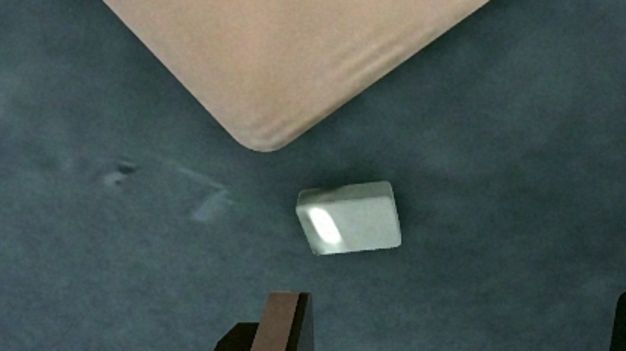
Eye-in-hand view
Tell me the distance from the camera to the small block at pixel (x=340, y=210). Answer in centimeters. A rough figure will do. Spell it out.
sixteen centimetres
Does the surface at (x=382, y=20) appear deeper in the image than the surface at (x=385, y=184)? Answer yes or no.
no
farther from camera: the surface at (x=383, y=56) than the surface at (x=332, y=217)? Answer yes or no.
no
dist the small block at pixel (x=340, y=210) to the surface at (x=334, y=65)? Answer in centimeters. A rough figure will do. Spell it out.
five centimetres
